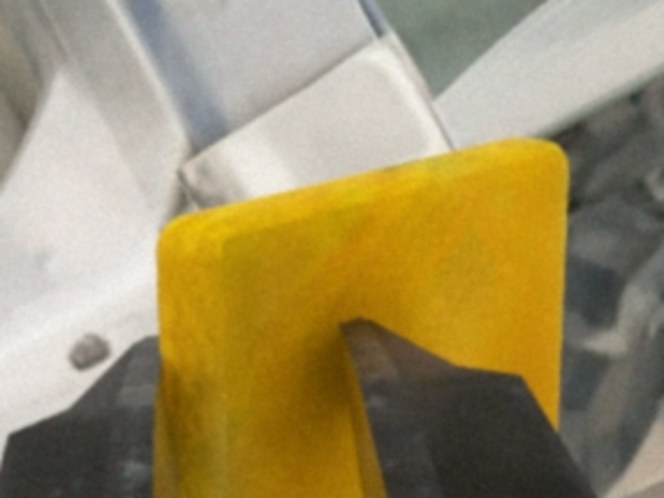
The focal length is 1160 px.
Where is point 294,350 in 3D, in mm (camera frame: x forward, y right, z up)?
(127, -4, -11)

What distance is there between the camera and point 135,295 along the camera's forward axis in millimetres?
301

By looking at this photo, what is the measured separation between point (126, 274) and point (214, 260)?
0.223 metres

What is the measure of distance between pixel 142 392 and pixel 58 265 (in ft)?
0.756

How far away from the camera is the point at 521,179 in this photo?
16.3cm

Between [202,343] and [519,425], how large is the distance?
37 mm

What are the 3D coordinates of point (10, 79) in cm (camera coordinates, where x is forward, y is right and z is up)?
(41.3, -11.7, 6.2)

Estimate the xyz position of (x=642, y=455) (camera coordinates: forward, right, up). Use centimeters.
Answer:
(32.2, 8.2, -5.5)

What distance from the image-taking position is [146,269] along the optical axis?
1.074ft

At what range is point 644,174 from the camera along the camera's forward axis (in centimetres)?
30.2

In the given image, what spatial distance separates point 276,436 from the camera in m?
0.127

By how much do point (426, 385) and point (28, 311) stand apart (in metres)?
0.234

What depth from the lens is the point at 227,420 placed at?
0.122m

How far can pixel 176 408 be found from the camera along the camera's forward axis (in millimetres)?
124

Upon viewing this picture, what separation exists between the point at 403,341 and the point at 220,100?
0.200 meters

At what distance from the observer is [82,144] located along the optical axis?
34.7cm

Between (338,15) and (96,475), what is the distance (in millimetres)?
202

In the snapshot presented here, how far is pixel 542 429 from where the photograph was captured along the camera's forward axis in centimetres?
9.7
